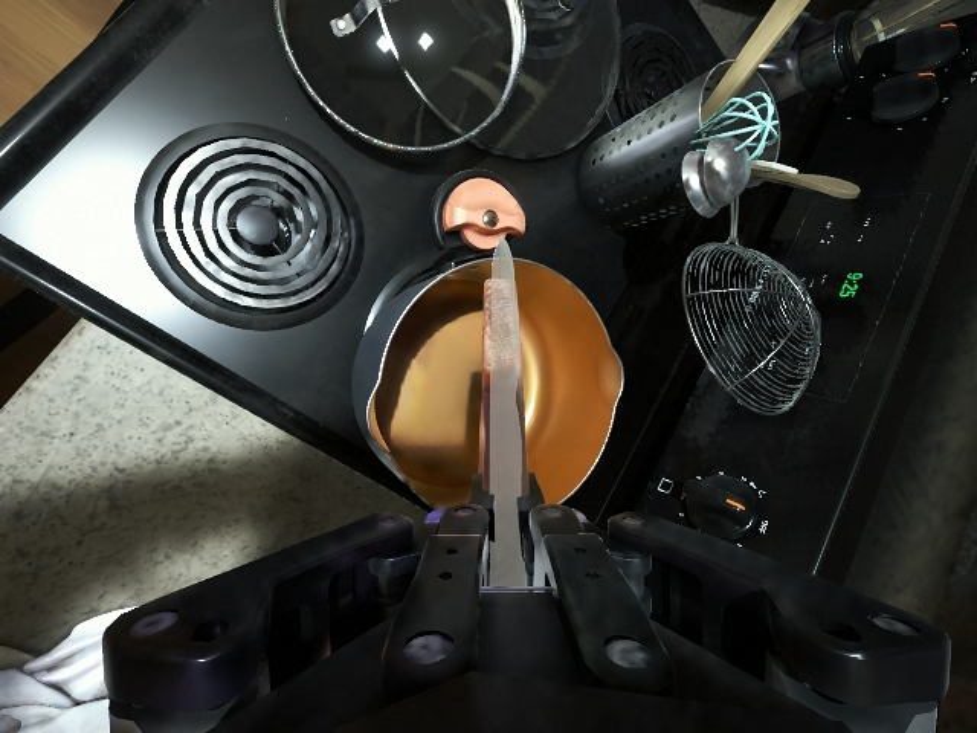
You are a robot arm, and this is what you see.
From the tips of the fingers, how far forward along the approach axis is the steel utensil at (706, 190)?
Answer: 24.7 centimeters
fingertips—the steel skimmer at (733, 234) distance?
Answer: 37.4 centimeters
Check: the steel utensil at (706, 190) lies to the left of the end effector?
Answer: no
Report the horizontal and vertical correction that brings the gripper in line with the teal whisk.
Answer: right: 21.5 centimeters; up: 21.9 centimeters
